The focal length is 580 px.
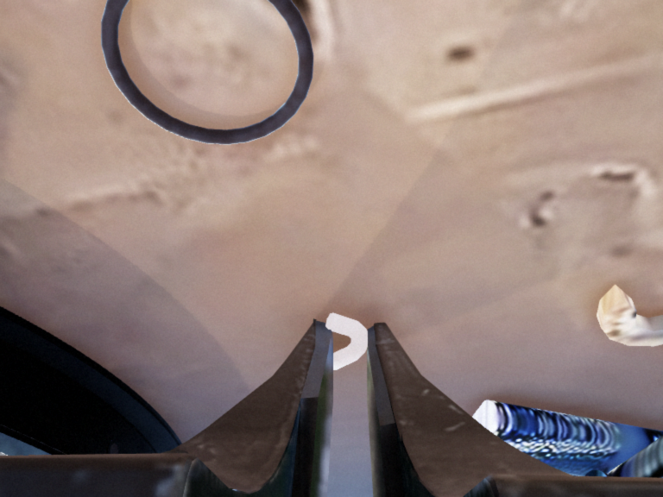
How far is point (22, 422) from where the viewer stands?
0.462 feet

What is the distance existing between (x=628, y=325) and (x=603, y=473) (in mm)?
68

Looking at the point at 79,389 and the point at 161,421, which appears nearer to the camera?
the point at 79,389

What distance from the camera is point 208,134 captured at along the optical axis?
9.6 cm

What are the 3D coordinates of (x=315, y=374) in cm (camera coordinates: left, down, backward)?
(0.3, 2.2, -10.2)

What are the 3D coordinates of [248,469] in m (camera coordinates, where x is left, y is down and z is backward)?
(0.009, 0.025, -0.066)

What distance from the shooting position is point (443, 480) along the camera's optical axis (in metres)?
0.06

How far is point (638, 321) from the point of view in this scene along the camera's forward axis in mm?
136

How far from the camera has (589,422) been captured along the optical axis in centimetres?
17.5

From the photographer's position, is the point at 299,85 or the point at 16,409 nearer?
the point at 299,85

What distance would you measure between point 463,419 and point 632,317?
6.9 centimetres

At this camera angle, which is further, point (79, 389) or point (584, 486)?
point (79, 389)

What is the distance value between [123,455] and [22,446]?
0.392ft

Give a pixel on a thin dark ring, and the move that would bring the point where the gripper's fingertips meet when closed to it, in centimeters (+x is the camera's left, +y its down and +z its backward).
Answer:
[177, 126], offset (2.9, -3.7, 4.5)

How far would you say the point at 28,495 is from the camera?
30mm

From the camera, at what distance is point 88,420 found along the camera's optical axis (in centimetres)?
16.1

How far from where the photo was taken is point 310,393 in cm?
9.4
